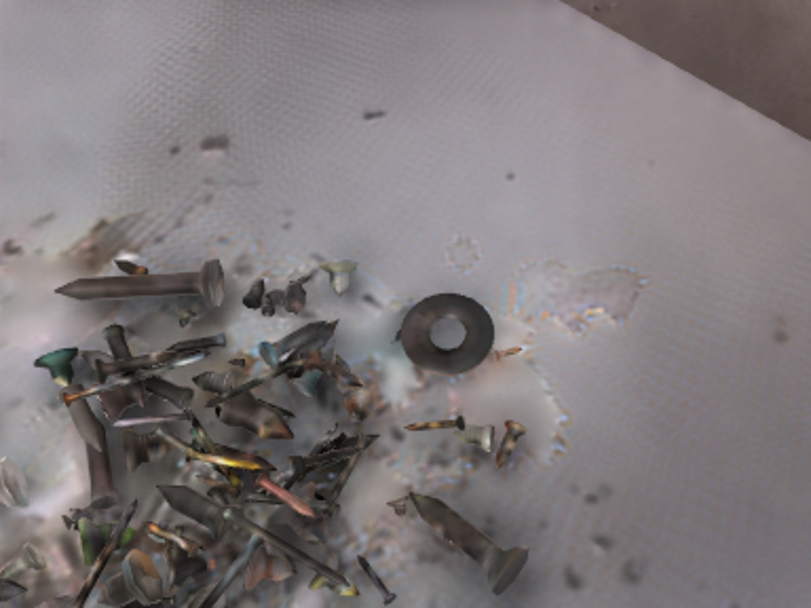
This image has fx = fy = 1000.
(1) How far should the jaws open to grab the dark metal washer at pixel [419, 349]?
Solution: approximately 0.020m
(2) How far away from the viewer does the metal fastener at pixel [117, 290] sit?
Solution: approximately 0.217m
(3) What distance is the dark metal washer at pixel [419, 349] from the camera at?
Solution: approximately 0.216m
